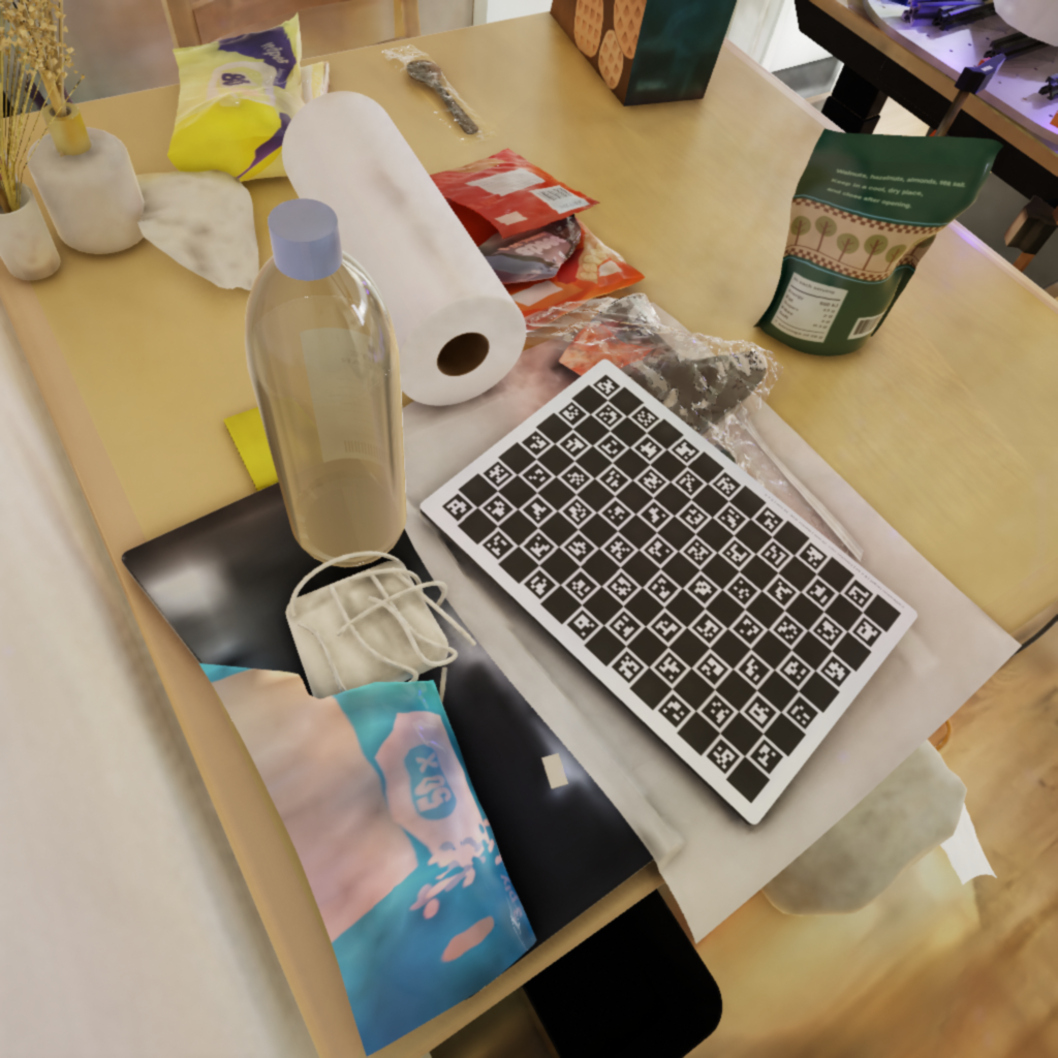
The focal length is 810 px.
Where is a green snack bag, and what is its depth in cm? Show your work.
Position in the image: (851, 246)
Edges: (808, 354), (913, 136)
Size in the image = sqrt((913 - 808)^2 + (354 - 136)^2) = 242 px
Physical size ≈ 19.2 cm
Distance = focal length * physical size / size in the image = 810 * 19.2 / 242 = 64.3 cm
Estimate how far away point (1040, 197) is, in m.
0.993
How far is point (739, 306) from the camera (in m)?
0.762
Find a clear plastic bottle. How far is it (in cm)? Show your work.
Position in the image: (350, 463)
Edges: (260, 413), (401, 396)
Size in the image = sqrt((401 - 260)^2 + (413 - 396)^2) = 142 px
Physical size ≈ 7.5 cm
Distance = focal length * physical size / size in the image = 810 * 7.5 / 142 = 42.8 cm
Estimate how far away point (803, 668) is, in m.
0.538
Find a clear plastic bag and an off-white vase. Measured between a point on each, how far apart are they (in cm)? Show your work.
Clear plastic bag: pixel (664, 370), depth ≈ 63.6 cm
Off-white vase: pixel (105, 206), depth ≈ 66.7 cm
Gap in the image plane ≈ 47.9 cm
Depth gap = 66.7 - 63.6 = 3.1 cm
Total distance = sqrt(gap in the image plane^2 + depth gap^2) = sqrt(47.9^2 + 3.1^2) = 48.0 cm
